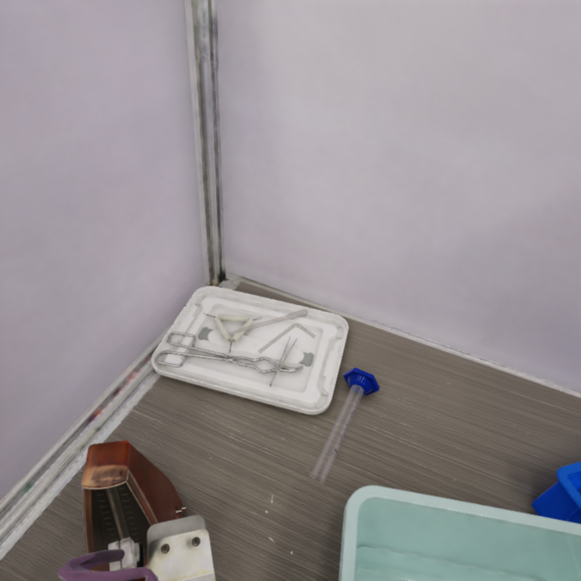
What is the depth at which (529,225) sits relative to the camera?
2.099 ft

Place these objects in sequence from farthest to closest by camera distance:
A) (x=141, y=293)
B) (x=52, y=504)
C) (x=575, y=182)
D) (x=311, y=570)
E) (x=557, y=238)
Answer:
1. (x=141, y=293)
2. (x=557, y=238)
3. (x=575, y=182)
4. (x=52, y=504)
5. (x=311, y=570)

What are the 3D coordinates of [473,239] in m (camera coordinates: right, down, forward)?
(0.281, -0.079, 0.686)

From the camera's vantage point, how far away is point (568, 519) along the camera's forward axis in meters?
0.528

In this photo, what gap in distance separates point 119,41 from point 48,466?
0.583 meters

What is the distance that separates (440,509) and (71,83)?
59.5 cm

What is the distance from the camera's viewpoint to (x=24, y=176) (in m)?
0.482

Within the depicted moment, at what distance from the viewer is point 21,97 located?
17.76 inches

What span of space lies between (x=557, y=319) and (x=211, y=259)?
63.4cm

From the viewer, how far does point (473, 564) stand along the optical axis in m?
0.484

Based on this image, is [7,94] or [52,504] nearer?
[7,94]

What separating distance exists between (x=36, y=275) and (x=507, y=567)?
24.65 inches

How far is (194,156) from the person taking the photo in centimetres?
77.1

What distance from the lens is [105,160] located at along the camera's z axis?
0.583m

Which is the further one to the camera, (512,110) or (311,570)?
(512,110)

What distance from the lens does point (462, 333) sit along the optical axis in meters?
0.799

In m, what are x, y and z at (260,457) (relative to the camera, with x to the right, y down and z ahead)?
(-0.041, 0.229, 0.613)
